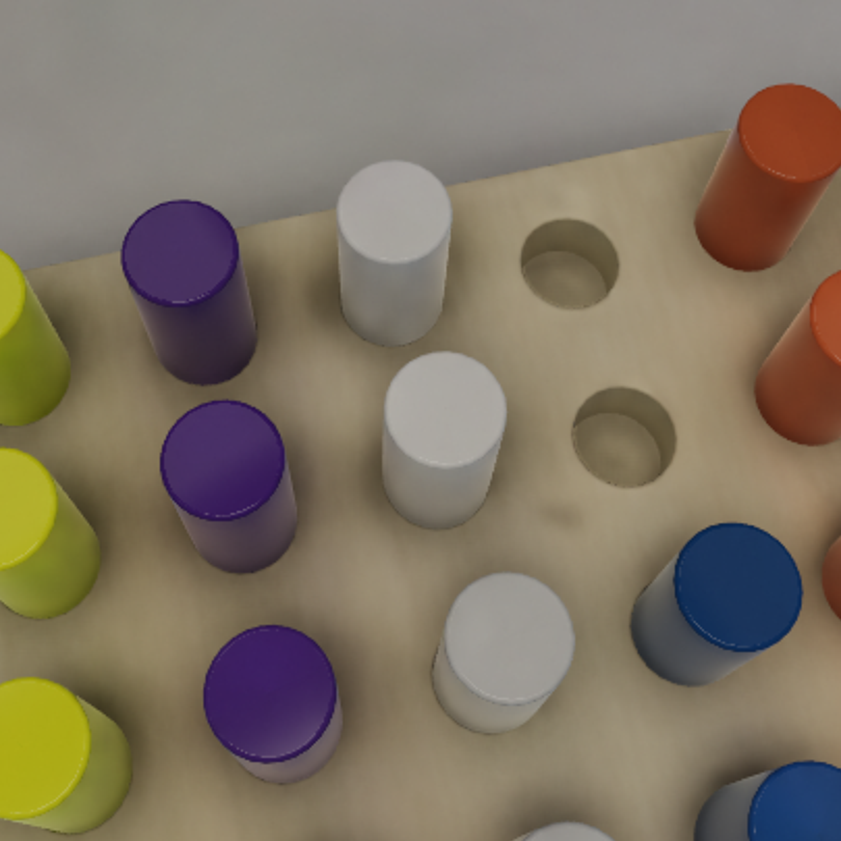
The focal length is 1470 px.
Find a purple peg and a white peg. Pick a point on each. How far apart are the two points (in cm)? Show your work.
Purple peg: at (225, 466), depth ≈ 16.7 cm
White peg: at (385, 297), depth ≈ 18.8 cm
Offset across the image ≈ 2.6 cm
Depth offset = 18.8 − 16.7 = 2.1 cm
Straight-line distance = √(offset across the image² + depth offset²) = √(2.6² + 2.1²) = 3.3 cm
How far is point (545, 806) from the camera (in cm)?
17.9
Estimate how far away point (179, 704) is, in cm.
18.4
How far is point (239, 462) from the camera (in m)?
0.17
